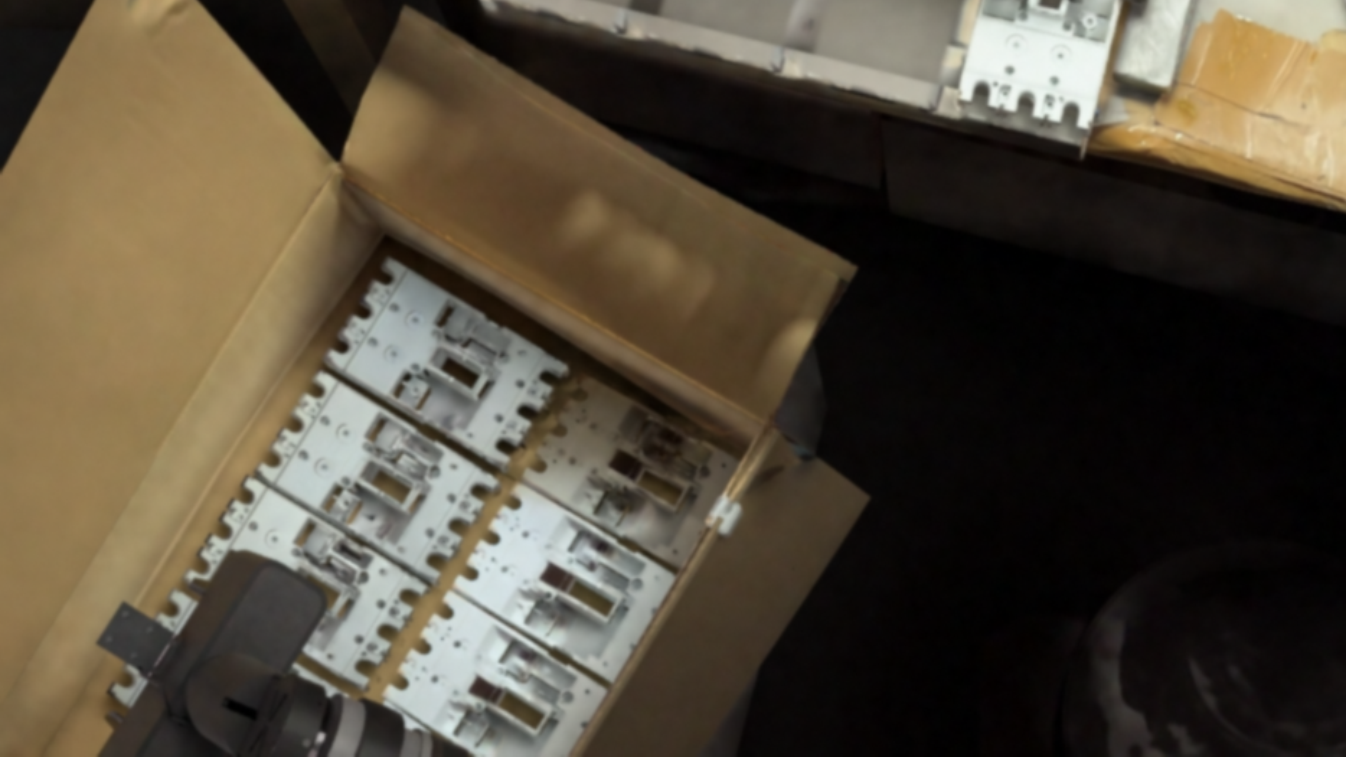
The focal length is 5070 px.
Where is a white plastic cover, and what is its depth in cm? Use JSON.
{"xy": [340, 414], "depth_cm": 310.7}
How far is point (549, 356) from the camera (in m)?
3.12
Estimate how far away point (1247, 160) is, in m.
2.86
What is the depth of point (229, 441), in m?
3.11
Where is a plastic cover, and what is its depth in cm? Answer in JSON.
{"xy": [597, 640], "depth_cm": 309.2}
